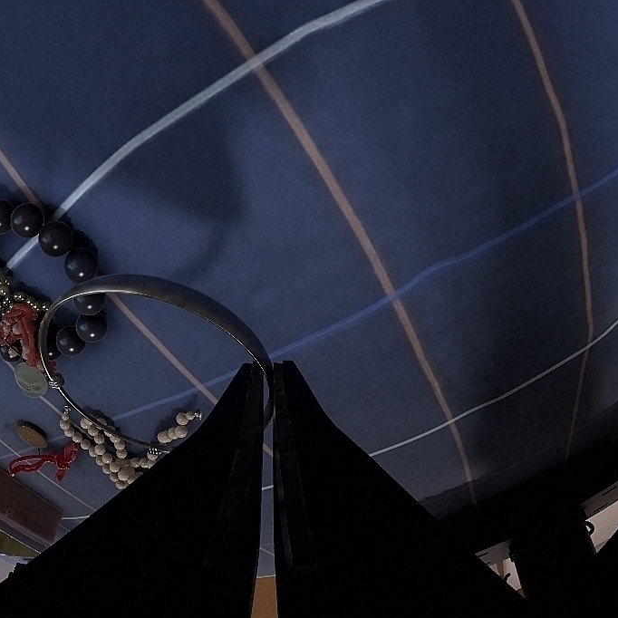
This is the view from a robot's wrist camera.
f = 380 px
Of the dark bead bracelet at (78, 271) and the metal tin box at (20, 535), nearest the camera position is the dark bead bracelet.
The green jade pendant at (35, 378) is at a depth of 0.14 meters.
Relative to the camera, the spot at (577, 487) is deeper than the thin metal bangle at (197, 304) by 0.13 meters.
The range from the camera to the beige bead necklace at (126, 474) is 0.18 meters.
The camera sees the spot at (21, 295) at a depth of 0.12 meters.
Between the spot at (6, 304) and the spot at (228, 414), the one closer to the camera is the spot at (228, 414).
